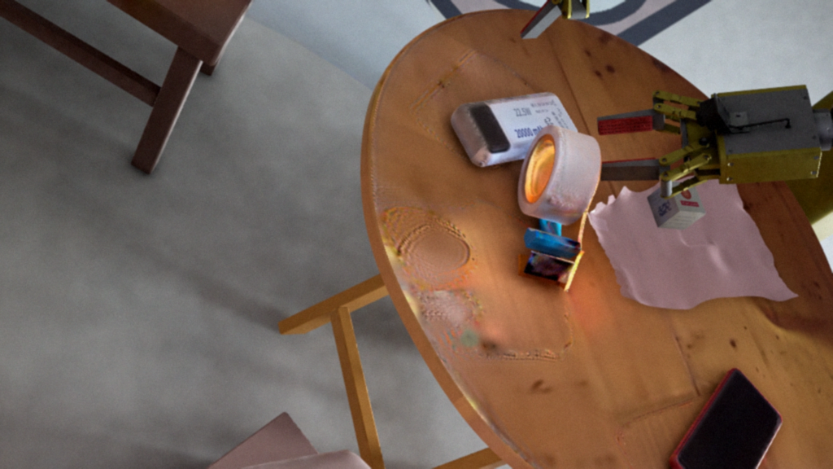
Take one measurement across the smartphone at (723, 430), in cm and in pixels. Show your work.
True size ≈ 8.3 cm
Edges: (698, 414), (763, 457)
Apparent size = √((763 - 698)² + (457 - 414)²) = 78 px
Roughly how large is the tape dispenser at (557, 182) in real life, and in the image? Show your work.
True size ≈ 15.5 cm
Edges: (537, 280), (569, 129)
Apparent size = √((569 - 537)² + (280 - 129)²) = 154 px
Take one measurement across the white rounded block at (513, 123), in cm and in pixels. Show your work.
True size ≈ 7.1 cm
Edges: (508, 97), (520, 159)
Apparent size = √((520 - 508)² + (159 - 97)²) = 63 px
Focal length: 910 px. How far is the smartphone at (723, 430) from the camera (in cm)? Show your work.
Distance from the camera = focal length × true size / apparent size = 910 × 8.3 / 78 = 96.8 cm
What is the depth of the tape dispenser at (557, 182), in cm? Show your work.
Distance from the camera = focal length × true size / apparent size = 910 × 15.5 / 154 = 91.6 cm
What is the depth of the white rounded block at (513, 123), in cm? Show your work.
Distance from the camera = focal length × true size / apparent size = 910 × 7.1 / 63 = 102.6 cm
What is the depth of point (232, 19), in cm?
118.6
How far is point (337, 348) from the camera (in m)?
1.347
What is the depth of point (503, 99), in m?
0.994
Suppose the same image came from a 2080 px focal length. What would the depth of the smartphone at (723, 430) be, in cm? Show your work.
Distance from the camera = focal length × true size / apparent size = 2080 × 8.3 / 78 = 221.3 cm
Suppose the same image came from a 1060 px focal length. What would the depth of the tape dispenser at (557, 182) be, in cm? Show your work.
Distance from the camera = focal length × true size / apparent size = 1060 × 15.5 / 154 = 106.7 cm
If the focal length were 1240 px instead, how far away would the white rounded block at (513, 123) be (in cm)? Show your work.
Distance from the camera = focal length × true size / apparent size = 1240 × 7.1 / 63 = 139.7 cm
